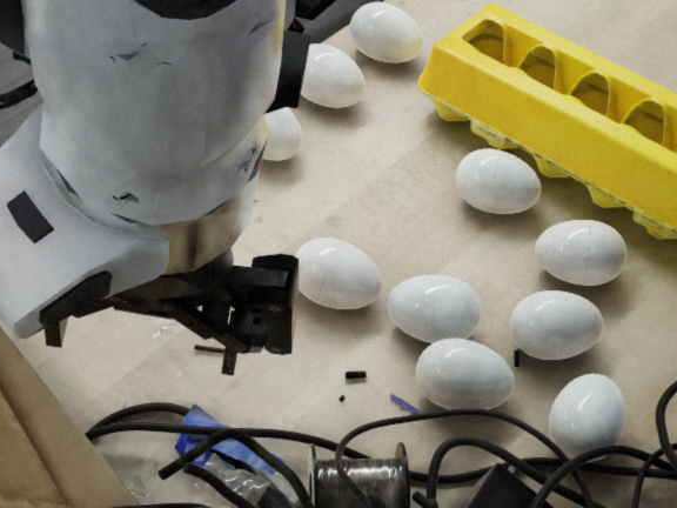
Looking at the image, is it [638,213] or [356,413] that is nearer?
[356,413]

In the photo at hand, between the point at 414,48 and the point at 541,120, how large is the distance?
0.15 metres

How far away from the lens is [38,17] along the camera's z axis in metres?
0.42

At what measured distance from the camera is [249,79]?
42.7cm

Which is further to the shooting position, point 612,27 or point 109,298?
point 612,27

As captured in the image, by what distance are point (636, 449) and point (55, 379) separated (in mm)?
367

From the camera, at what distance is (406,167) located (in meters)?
0.98

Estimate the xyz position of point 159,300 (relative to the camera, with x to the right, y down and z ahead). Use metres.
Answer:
(-0.084, 0.022, 0.607)

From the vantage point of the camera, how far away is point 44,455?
756mm

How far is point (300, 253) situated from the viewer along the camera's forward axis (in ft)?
2.83

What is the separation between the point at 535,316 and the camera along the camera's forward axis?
0.83 metres

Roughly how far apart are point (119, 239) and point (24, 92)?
0.790 feet

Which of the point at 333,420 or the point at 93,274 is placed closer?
the point at 93,274

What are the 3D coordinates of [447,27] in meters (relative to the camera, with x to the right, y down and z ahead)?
(0.092, -0.192, 1.099)

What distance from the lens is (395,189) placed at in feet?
3.16

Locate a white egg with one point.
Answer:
(516,188)

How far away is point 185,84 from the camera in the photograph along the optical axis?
409mm

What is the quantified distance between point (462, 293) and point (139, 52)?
475 mm
